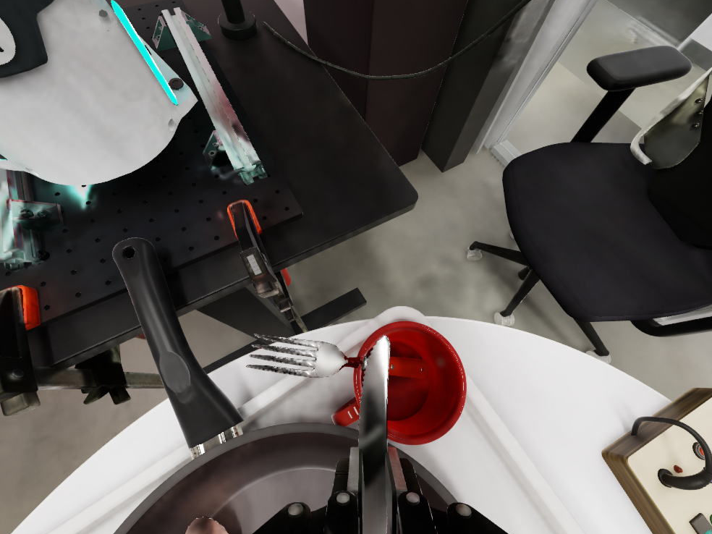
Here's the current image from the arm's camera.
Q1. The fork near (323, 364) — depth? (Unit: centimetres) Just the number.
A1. 19.1

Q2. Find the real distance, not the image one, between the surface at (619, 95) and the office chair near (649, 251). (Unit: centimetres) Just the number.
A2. 40.0

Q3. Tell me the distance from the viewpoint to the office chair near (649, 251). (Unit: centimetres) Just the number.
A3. 68.5

